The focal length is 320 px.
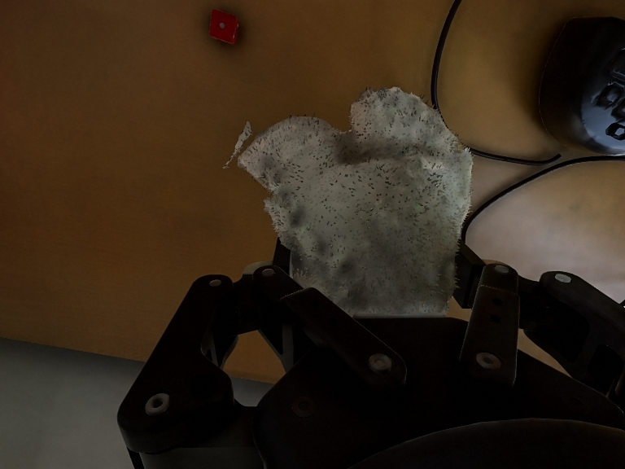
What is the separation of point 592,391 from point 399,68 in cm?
20.8

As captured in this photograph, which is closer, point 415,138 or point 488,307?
point 488,307

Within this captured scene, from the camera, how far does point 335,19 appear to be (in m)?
0.21

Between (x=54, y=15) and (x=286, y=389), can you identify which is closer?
(x=286, y=389)

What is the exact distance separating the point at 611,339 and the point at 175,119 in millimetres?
256

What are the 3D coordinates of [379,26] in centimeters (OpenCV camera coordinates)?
(4.4, -13.6, 20.8)

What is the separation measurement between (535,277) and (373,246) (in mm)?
252

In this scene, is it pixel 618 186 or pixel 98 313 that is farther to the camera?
pixel 98 313

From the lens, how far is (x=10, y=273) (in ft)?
0.90

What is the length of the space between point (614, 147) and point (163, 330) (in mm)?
387

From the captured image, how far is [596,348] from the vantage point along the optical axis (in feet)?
0.32

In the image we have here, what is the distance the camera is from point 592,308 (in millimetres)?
98

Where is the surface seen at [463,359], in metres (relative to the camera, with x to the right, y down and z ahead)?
(0.035, 0.029, 0.074)

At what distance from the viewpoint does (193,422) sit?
0.07m

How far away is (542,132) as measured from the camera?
0.778 ft

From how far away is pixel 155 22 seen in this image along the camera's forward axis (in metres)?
0.20

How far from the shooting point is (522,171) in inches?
9.80
